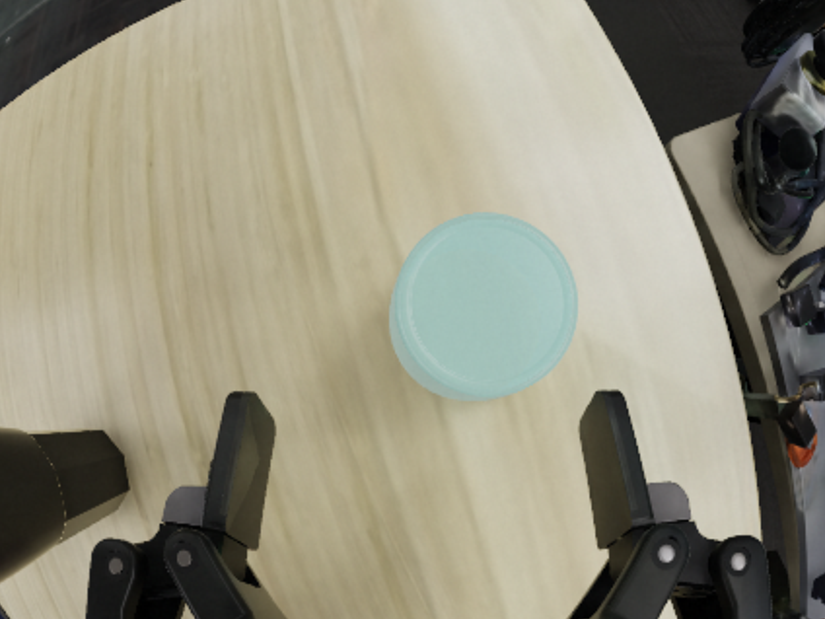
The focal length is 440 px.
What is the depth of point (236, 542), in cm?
8.5
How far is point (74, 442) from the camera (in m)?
0.170
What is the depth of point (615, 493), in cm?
8.8
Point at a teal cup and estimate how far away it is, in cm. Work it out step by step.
Pixel: (501, 337)
Opposite edges: (389, 306), (577, 306)
Apparent span = 577 - 389 = 188 px
Physical span ≈ 5.6 cm
Distance = focal length · physical span / apparent span = 440 · 5.6 / 188 = 13.1 cm
